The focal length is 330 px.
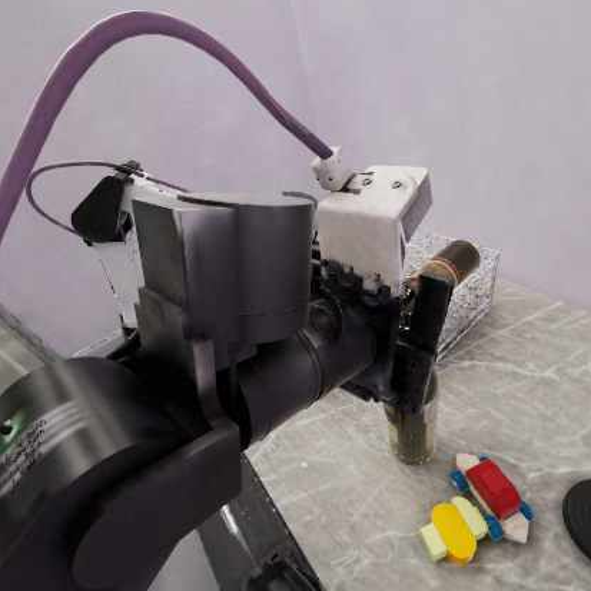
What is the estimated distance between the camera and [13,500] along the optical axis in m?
0.094

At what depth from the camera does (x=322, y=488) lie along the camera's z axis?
50.7cm

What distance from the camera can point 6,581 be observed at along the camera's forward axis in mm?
84

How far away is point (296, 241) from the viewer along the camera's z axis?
0.428ft

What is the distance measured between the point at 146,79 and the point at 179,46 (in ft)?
0.370

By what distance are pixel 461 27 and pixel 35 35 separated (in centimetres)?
82.5

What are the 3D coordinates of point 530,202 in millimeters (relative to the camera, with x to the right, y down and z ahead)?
(483, -188, 648)

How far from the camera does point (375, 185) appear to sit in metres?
0.190

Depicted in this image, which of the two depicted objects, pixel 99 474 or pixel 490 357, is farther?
pixel 490 357

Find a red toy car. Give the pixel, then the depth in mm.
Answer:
(505,528), 380 mm

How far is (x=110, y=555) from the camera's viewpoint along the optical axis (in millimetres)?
96

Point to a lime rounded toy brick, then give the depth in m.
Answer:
(464,508), 0.406 m

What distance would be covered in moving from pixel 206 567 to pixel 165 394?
0.483 meters

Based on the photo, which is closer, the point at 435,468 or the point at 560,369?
the point at 435,468

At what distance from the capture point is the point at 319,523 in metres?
0.470

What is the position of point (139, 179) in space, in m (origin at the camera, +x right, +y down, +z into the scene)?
(-0.244, -0.181, 0.553)

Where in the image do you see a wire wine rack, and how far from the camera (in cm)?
[495,265], 63.2 cm

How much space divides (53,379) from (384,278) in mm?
166

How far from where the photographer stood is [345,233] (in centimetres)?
19.9

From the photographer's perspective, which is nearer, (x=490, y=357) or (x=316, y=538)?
(x=316, y=538)
